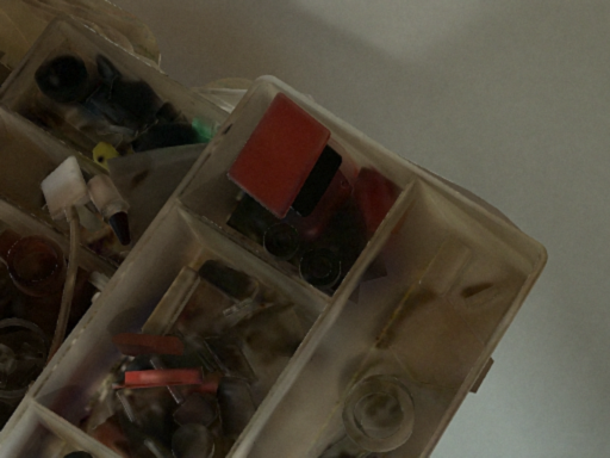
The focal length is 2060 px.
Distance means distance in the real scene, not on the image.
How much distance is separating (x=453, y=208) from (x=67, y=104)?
21.6 cm

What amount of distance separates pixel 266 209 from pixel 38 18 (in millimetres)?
223

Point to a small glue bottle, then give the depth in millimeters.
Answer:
(104,189), 946 millimeters

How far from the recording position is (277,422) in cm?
88.5

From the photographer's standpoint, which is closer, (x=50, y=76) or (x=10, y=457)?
(x=10, y=457)

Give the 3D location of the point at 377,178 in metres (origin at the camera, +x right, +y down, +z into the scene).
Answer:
(0.032, -0.022, 0.911)

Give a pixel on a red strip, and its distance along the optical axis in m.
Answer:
(163, 375), 0.878 m

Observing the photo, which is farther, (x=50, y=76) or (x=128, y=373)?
(x=50, y=76)

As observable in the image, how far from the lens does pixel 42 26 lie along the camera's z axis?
108.5 centimetres

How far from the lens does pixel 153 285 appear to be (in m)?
0.905

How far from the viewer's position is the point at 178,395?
878mm

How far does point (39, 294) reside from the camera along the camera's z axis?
0.954 meters

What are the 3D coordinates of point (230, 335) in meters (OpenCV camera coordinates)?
(-0.032, 0.047, 0.898)

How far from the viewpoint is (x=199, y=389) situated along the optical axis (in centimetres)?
88.3

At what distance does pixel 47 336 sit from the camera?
95.7cm

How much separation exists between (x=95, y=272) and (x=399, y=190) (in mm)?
146

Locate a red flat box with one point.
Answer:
(294, 149)

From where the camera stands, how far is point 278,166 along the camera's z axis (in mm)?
889

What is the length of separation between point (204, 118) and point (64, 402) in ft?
0.542

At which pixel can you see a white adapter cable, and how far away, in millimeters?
[68, 193], 949 millimeters
